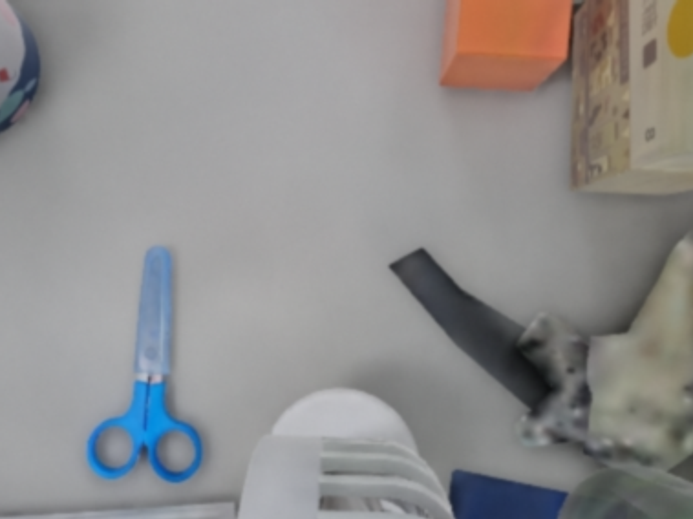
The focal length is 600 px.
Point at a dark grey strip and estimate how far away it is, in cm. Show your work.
Location: (481, 344)
Edge pixels: (400, 259), (551, 390)
Size in pixels = sqrt((551 - 400)**2 + (390 - 259)**2) = 200 px
Actual size ~ 10.7 cm
Depth = focal length * actual size / size in pixels = 600 * 10.7 / 200 = 32.1 cm
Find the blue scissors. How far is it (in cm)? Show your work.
Location: (138, 419)
Edge pixels: (118, 416), (193, 475)
Size in pixels = sqrt((193 - 118)**2 + (475 - 416)**2) = 95 px
Actual size ~ 5.1 cm
Depth = focal length * actual size / size in pixels = 600 * 5.1 / 95 = 32.2 cm
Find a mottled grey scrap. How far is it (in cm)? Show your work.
Location: (560, 357)
Edge pixels: (550, 443), (556, 318)
Size in pixels = sqrt((556 - 550)**2 + (443 - 318)**2) = 125 px
Actual size ~ 6.6 cm
Depth = focal length * actual size / size in pixels = 600 * 6.6 / 125 = 31.7 cm
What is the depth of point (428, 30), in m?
0.322
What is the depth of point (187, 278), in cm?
32.6
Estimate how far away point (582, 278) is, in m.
0.321
